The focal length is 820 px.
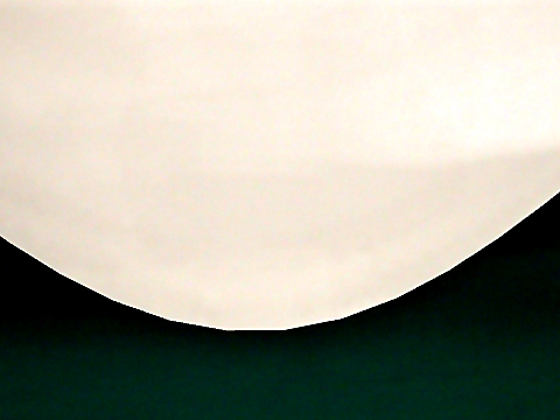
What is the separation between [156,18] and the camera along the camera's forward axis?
0.223ft

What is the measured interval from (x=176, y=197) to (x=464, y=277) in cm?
3.6

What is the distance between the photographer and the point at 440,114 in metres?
0.072

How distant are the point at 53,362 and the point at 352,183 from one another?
0.143 ft

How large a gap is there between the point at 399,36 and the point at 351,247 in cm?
2.0

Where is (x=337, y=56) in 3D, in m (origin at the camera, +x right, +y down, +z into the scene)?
(0.005, -0.013, 0.069)

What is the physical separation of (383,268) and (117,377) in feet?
0.118

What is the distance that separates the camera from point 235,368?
0.095 metres

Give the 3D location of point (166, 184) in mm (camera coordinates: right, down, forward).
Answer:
(-10, -2, 74)

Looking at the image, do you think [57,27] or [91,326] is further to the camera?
[91,326]

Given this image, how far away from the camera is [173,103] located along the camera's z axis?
7.1 centimetres

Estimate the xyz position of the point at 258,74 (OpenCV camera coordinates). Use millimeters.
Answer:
(-2, -12, 70)

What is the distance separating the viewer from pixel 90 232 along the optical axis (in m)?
0.076

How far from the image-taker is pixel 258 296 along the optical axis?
8.0 centimetres

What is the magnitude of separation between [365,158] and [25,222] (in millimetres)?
32

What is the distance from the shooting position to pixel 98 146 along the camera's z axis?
72 millimetres

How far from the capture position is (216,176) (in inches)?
2.89

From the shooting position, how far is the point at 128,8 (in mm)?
68

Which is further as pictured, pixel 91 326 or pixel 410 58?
pixel 91 326

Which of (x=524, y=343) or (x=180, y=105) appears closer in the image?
(x=180, y=105)
